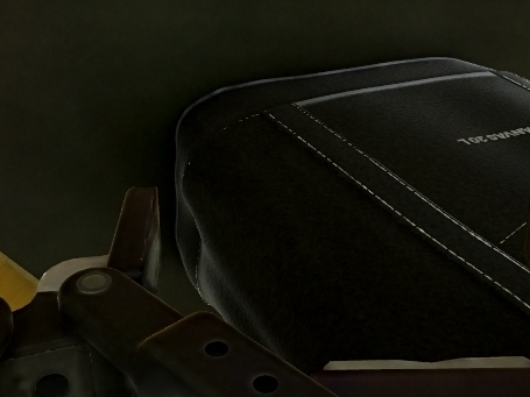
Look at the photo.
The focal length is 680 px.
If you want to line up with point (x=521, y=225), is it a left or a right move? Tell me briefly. My answer: right.
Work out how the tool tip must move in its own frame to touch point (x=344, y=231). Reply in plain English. 4.2 cm right, 10.5 cm down and 17.3 cm forward from the fingertips.
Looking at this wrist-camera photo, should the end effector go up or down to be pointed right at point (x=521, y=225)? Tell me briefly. Down, in its own frame.
